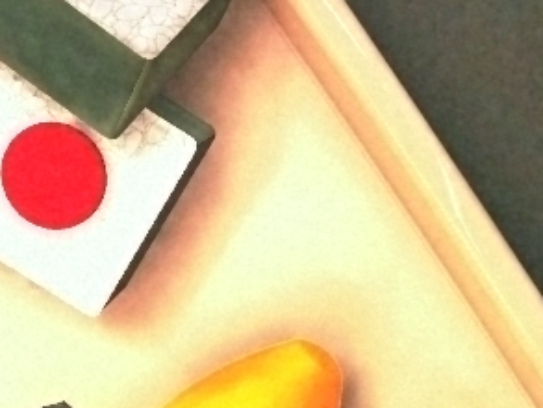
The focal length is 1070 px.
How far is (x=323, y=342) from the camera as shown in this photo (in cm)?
20.3

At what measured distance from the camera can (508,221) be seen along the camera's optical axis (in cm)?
19.9

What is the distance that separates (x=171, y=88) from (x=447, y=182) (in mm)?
53

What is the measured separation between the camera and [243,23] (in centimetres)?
19.6

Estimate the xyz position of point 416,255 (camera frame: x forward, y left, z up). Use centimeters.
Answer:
(20.0, -2.7, -1.0)

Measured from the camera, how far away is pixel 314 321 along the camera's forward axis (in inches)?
7.98

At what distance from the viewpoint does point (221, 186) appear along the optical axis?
0.658ft

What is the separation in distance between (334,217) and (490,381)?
0.043 metres

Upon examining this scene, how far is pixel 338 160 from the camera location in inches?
7.80

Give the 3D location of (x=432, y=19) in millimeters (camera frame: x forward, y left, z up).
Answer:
(195, -29, 33)

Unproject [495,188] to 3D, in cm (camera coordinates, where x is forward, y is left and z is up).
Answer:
(19.8, -4.1, 0.3)

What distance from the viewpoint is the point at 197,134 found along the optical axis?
18.4 centimetres

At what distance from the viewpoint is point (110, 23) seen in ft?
0.520

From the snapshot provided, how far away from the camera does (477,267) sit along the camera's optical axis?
0.188 m
